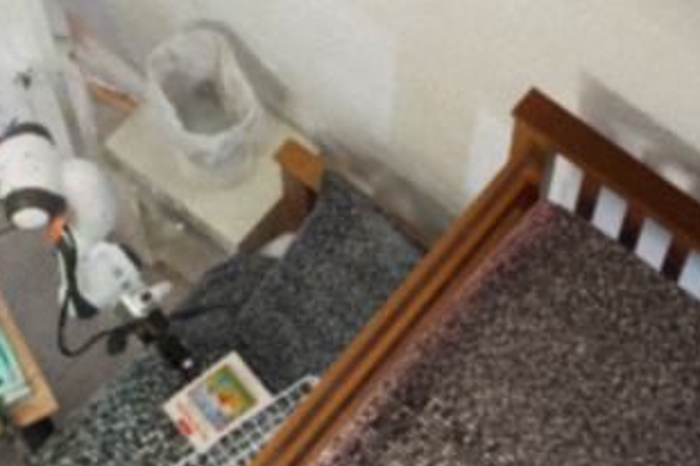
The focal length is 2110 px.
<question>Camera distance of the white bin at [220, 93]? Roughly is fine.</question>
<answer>Depth: 473 cm.</answer>
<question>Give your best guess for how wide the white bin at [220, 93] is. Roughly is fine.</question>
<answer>21 cm, roughly.</answer>
